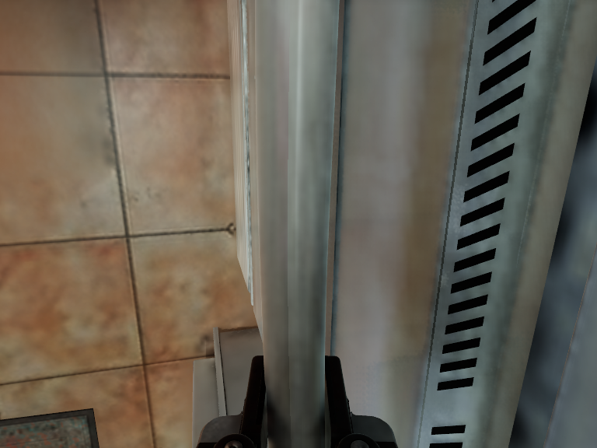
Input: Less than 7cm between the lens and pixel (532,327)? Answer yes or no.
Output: no
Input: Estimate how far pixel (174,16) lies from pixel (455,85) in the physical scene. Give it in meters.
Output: 0.838m
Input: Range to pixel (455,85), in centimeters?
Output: 12.7cm
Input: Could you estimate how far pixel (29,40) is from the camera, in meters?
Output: 0.756m
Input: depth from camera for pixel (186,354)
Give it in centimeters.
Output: 104.9cm
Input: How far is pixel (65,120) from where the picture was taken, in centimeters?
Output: 81.3cm
